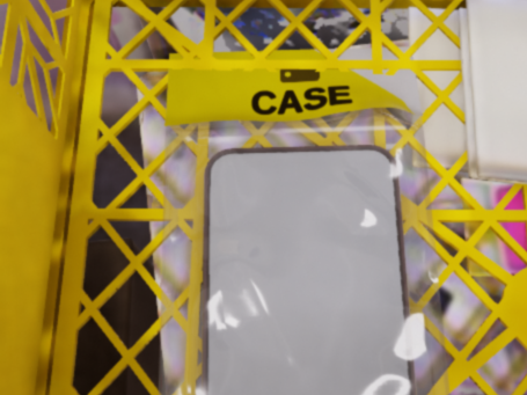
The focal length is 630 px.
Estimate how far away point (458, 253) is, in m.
0.239
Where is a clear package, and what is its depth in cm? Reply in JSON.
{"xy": [346, 301], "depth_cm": 22.5}
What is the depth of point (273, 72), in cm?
26.1
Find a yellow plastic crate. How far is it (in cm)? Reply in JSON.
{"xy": [38, 273], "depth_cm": 23.0}
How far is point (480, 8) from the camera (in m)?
0.262
